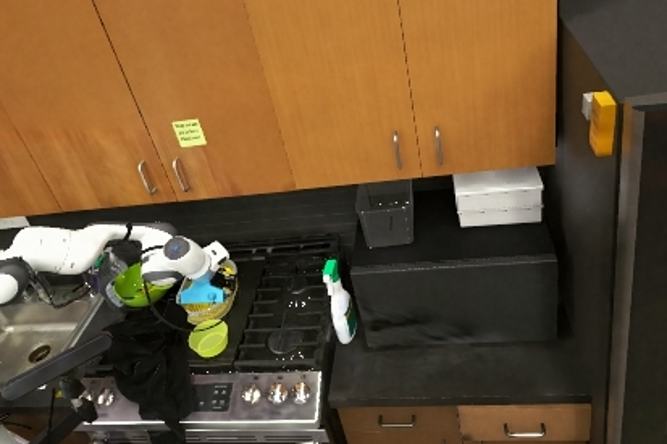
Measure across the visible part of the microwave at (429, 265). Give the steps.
Actual span: about 54.2 cm
Edge pixels: (350, 269), (558, 261)
Span in pixels = sqrt((558 - 350)^2 + (269 - 261)^2) = 208 px
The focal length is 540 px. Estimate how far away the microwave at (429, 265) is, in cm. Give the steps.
Distance = focal length * actual span / span in pixels = 540 * 54.2 / 208 = 140.7 cm
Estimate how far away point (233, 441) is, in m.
1.581
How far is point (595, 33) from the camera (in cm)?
112.2
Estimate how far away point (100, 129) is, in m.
1.497
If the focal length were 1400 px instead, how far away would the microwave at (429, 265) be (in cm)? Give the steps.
Distance = focal length * actual span / span in pixels = 1400 * 54.2 / 208 = 364.8 cm
